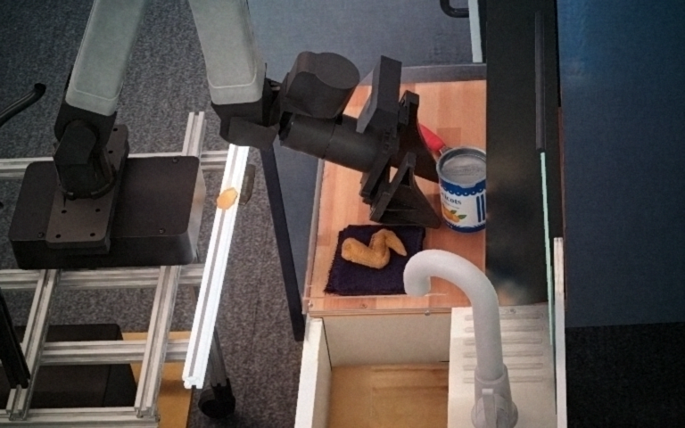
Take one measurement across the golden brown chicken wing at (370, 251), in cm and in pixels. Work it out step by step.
True size ≈ 7.0 cm
Edge pixels: (344, 258), (402, 243)
Apparent size = √((402 - 344)² + (258 - 243)²) = 60 px
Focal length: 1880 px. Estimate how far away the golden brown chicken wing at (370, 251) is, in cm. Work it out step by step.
Depth = focal length · true size / apparent size = 1880 · 7.0 / 60 = 219.3 cm
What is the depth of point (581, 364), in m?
2.704
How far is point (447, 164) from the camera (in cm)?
216.1
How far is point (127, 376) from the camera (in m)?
2.282
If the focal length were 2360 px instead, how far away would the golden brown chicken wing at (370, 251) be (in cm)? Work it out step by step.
Depth = focal length · true size / apparent size = 2360 · 7.0 / 60 = 275.3 cm
